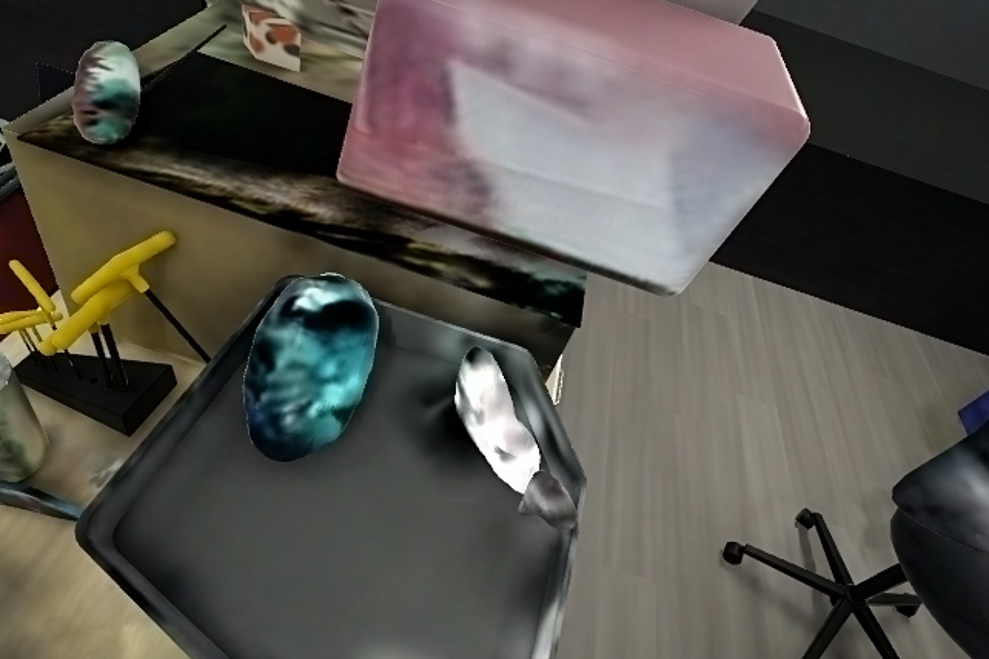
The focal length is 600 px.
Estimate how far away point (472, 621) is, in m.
0.51
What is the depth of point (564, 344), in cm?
70.6
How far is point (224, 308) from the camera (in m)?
0.80
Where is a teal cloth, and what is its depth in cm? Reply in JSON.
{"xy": [319, 344], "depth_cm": 53.9}
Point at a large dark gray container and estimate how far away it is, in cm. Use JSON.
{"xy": [453, 596], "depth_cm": 51.9}
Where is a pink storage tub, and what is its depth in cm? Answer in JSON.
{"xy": [544, 74], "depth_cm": 56.1}
